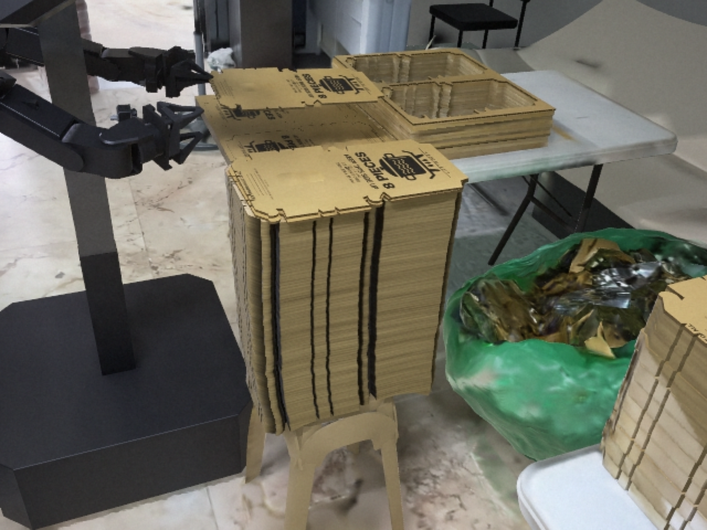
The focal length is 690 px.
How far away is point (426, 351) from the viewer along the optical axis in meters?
1.367

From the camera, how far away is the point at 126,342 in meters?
1.656

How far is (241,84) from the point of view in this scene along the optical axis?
1521 millimetres

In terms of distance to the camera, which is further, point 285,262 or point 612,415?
point 285,262

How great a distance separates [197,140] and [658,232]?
131.4 centimetres

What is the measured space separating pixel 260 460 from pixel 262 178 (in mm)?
874

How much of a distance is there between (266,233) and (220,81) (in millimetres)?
627

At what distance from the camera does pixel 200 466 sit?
1654 mm

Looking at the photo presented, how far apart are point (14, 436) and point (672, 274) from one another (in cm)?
171.9

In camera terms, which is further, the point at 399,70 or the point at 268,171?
the point at 399,70

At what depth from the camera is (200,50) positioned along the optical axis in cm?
323.9

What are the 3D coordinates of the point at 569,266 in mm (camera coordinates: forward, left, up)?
(1814, -571, -4)

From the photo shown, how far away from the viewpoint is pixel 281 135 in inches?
65.84

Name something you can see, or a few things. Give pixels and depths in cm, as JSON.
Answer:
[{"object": "tan plastic stool", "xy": [303, 442], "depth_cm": 137.5}]

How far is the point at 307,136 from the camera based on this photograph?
1.676m

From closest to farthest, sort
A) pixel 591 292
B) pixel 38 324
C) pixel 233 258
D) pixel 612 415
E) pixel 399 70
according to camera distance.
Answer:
pixel 612 415
pixel 233 258
pixel 591 292
pixel 38 324
pixel 399 70

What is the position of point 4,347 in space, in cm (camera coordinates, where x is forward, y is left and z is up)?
(174.5, 88.8, -21.0)

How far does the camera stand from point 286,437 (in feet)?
4.619
